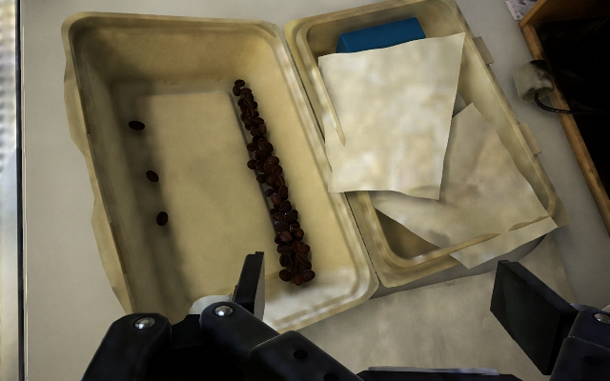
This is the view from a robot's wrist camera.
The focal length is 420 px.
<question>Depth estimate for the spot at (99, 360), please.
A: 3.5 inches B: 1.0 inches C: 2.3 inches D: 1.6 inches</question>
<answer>A: 3.5 inches</answer>
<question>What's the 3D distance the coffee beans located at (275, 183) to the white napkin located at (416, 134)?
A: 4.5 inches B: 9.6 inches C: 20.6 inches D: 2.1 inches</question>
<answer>A: 4.5 inches</answer>
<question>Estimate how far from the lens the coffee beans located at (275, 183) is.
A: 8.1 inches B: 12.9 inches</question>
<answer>B: 12.9 inches</answer>
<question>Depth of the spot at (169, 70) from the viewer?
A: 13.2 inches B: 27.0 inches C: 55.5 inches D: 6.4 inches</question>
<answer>A: 13.2 inches</answer>
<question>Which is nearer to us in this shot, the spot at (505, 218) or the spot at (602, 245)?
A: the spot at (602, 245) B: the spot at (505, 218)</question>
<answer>B: the spot at (505, 218)</answer>
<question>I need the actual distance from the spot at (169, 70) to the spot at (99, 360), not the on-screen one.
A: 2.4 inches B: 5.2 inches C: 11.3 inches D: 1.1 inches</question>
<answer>C: 11.3 inches</answer>
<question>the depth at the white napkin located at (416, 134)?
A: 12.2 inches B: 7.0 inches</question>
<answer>A: 12.2 inches</answer>
